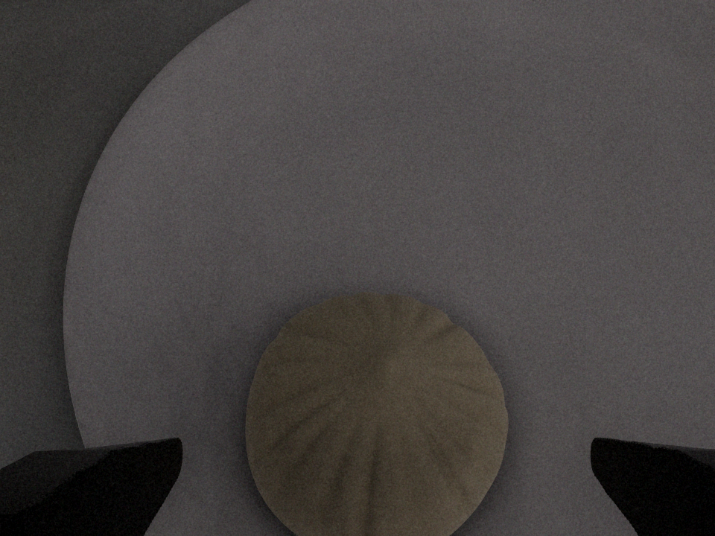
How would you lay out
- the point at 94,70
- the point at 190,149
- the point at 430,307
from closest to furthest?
the point at 430,307 → the point at 190,149 → the point at 94,70

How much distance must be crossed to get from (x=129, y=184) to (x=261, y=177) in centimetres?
5.0

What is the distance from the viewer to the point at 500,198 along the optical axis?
0.24 metres

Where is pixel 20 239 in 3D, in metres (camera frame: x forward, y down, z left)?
(0.237, -0.011, 0.132)

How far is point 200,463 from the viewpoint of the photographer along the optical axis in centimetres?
18.1

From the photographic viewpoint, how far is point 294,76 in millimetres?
264

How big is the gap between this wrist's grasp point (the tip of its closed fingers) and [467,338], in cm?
5.0

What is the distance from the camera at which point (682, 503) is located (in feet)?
0.30

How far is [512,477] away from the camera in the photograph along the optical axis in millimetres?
185

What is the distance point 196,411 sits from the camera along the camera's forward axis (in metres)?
0.19

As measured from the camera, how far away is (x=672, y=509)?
0.306 ft

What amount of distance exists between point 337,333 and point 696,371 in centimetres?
12.7

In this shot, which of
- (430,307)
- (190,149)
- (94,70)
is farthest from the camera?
(94,70)

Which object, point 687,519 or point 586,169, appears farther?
point 586,169

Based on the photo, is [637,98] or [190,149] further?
[637,98]

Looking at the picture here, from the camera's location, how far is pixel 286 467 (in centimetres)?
15.3

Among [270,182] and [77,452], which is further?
[270,182]

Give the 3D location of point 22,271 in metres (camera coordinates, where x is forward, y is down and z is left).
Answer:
(0.230, 0.001, 0.128)

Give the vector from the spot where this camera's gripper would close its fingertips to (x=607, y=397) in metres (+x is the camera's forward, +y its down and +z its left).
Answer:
(0.062, 0.003, -0.076)

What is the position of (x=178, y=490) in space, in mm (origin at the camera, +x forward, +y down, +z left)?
(174, 64, 52)

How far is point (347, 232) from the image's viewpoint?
229mm

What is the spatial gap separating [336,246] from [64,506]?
0.16 meters

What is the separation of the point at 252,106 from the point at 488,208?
10.8 centimetres

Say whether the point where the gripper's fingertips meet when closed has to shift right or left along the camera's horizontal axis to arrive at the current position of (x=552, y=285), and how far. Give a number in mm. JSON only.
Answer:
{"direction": "right", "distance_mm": 64}

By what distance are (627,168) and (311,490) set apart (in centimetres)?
17.9

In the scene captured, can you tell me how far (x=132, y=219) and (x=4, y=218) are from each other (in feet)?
0.21

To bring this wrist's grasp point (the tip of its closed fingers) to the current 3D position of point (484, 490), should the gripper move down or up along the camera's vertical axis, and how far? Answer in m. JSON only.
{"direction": "down", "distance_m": 0.021}
